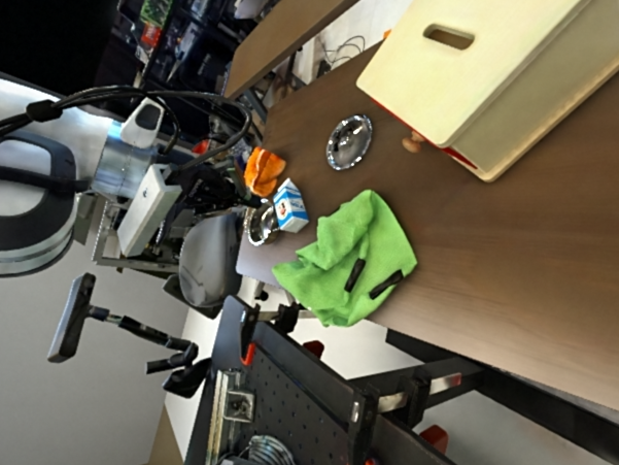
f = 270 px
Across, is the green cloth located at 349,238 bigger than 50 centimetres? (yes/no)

no

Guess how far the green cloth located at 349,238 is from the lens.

38.4 centimetres

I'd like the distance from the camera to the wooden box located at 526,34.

18.8 centimetres

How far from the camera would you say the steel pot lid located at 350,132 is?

45.7 centimetres

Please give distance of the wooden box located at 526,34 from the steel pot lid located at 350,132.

27.7 centimetres

